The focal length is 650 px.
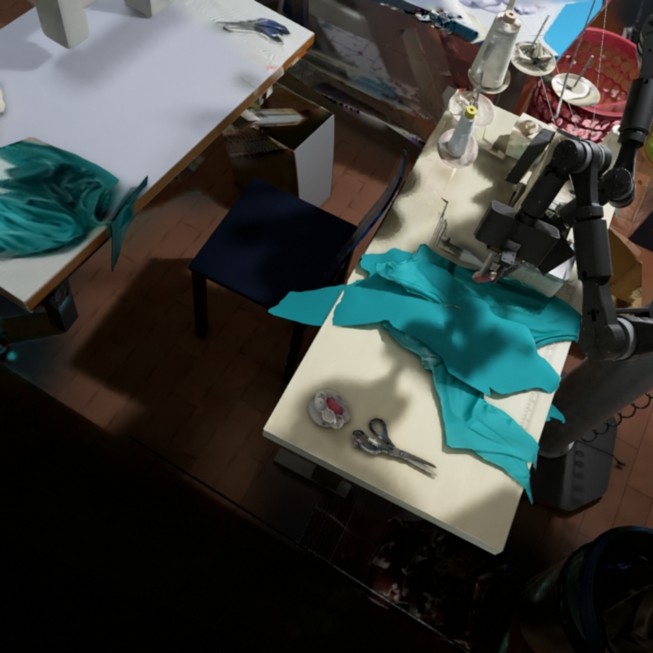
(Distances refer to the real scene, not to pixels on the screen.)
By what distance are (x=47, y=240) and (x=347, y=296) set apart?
70.3 cm

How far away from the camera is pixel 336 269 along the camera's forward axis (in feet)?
5.275

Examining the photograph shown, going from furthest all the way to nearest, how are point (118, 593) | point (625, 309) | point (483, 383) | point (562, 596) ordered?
point (562, 596) > point (118, 593) > point (483, 383) > point (625, 309)

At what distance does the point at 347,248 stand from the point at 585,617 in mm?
1036

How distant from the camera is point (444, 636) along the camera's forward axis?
1903 mm

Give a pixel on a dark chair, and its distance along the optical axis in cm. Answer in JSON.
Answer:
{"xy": [282, 243], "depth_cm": 201.3}

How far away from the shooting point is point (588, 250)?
1.180 meters

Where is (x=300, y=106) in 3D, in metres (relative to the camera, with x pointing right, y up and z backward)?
(-0.098, 0.835, -2.481)

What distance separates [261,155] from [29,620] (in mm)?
1686

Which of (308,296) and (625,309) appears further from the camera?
(308,296)

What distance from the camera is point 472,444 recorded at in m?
1.415

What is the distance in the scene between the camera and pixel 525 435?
144.6cm

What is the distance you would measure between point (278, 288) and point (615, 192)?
3.164 ft

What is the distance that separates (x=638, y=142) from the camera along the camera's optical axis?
4.401 ft

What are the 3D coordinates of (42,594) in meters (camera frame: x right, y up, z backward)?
(-0.813, -0.765, -1.872)

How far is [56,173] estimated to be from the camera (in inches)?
61.42

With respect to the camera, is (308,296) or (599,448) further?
(599,448)

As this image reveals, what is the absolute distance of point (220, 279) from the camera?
192.1 centimetres

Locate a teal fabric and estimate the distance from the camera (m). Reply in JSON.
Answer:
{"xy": [500, 355], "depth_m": 1.527}
